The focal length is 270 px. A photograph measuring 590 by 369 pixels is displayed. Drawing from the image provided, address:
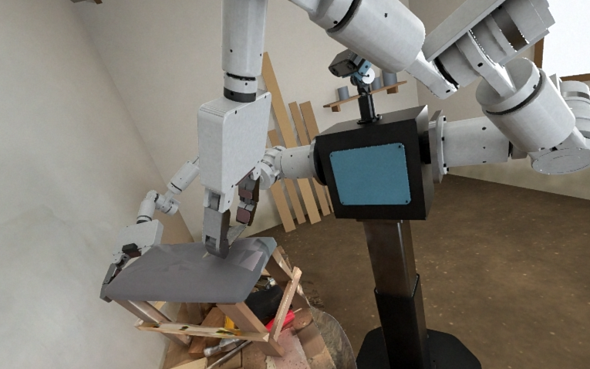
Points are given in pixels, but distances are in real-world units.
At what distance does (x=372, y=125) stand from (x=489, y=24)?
36.2 centimetres

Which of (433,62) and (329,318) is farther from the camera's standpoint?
(329,318)

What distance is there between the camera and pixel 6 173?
114.9 centimetres

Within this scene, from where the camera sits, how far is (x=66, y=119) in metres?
1.738

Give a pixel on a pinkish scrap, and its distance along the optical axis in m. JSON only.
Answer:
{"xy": [301, 367], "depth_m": 0.586}

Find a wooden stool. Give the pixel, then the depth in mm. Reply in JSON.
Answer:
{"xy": [169, 269], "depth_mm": 594}

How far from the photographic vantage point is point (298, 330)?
0.695 meters

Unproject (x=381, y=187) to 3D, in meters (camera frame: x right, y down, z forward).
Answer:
(0.247, 0.013, 0.761)

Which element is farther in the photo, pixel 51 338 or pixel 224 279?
pixel 51 338

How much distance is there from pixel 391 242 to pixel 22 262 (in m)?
1.380

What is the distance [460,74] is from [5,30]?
2.181 meters

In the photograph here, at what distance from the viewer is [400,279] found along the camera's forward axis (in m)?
0.880

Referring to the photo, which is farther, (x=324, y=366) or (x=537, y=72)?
(x=324, y=366)

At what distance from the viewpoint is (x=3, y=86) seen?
1.343m

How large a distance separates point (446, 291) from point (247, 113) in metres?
1.980

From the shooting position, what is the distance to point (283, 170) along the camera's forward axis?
0.963m

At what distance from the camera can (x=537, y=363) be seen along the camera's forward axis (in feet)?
4.019

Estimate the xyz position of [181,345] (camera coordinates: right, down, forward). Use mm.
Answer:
(-336, 483, 768)

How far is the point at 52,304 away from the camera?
1084 mm
